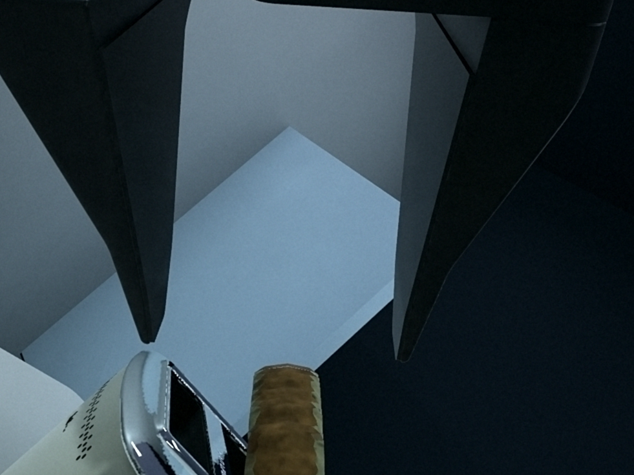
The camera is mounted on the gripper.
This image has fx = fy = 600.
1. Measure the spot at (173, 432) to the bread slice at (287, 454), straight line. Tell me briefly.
Going straight from the spot at (173, 432) to the bread slice at (287, 454) covers 349 mm.
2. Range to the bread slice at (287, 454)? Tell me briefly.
From the lens, the bread slice at (287, 454) is about 150 mm away.
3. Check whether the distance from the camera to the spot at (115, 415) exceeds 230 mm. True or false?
True
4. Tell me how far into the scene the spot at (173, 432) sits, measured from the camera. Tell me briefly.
The camera is separated from the spot at (173, 432) by 468 mm.
